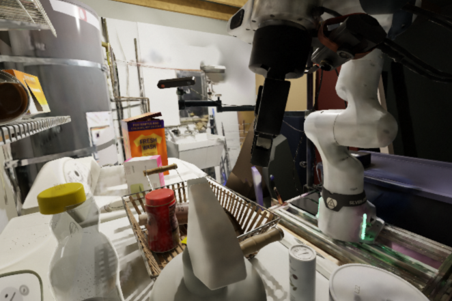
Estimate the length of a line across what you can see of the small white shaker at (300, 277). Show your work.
True span: about 4.1 cm
Edges: (288, 277), (315, 277)
Span in the image = 315 - 288 = 27 px
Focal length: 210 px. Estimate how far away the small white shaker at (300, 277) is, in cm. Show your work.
Depth = focal length * true span / span in the image = 210 * 4.1 / 27 = 31.9 cm
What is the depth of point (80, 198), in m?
0.212
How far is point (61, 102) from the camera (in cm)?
117.0
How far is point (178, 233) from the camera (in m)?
0.485
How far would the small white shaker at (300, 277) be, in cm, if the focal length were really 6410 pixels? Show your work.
Depth = focal length * true span / span in the image = 6410 * 4.1 / 27 = 973.4 cm
